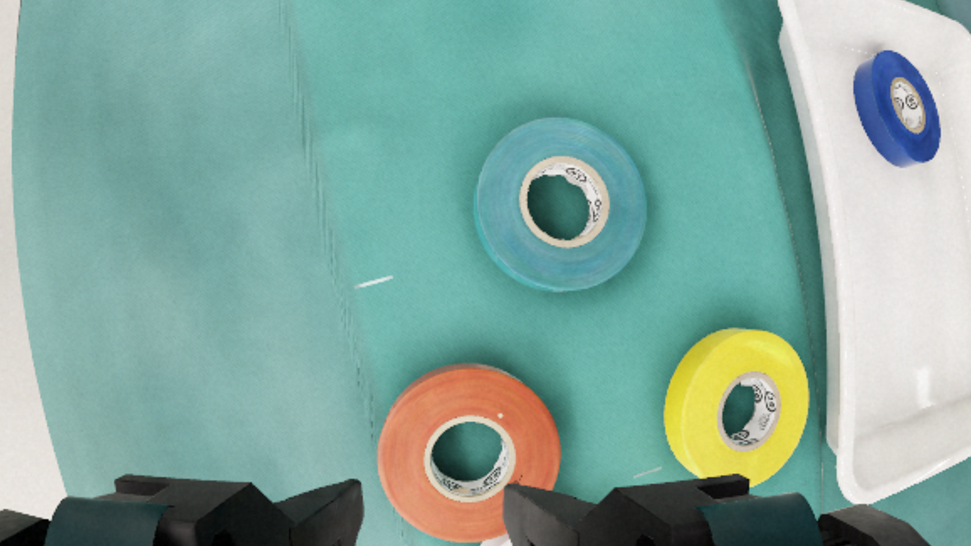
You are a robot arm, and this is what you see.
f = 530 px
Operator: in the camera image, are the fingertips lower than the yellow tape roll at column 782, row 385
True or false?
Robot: True
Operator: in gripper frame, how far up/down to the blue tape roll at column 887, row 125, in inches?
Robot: 6.5 up
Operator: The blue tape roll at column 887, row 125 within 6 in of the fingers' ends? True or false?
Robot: False
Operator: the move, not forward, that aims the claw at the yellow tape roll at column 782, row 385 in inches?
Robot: 6.4 right; 0.7 up
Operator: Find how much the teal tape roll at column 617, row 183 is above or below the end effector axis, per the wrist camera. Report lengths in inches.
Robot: 4.2 up
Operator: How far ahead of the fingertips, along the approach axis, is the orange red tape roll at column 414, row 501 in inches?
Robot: 2.6
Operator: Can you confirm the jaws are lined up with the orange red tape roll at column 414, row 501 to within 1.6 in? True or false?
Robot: True
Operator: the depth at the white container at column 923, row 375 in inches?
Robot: 9.3
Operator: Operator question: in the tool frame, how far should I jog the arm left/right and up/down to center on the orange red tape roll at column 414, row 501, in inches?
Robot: 0.3 left; 1.0 down
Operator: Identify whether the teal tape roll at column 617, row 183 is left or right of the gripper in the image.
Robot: right
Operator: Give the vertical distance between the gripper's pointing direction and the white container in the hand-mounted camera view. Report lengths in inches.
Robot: 0.4 up
